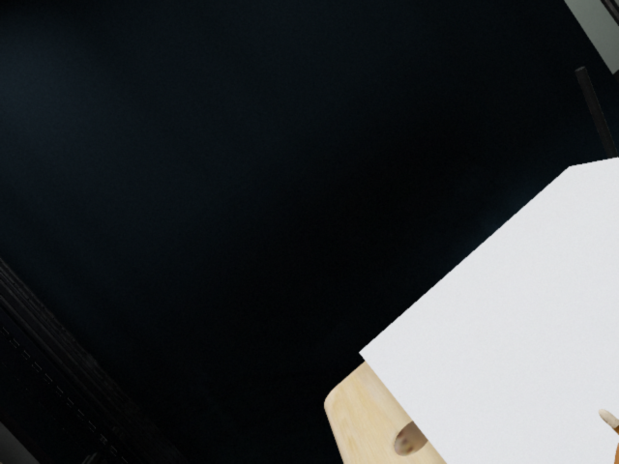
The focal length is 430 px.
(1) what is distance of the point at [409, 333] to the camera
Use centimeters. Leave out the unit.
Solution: 65.6
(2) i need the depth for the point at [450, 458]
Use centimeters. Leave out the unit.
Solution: 38.6
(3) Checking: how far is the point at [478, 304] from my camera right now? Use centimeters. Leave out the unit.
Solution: 58.3
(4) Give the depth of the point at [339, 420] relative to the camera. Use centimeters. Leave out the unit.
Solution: 62.1
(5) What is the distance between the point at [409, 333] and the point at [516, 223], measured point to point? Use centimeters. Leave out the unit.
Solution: 26.7
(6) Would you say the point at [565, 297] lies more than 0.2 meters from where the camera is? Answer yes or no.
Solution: yes
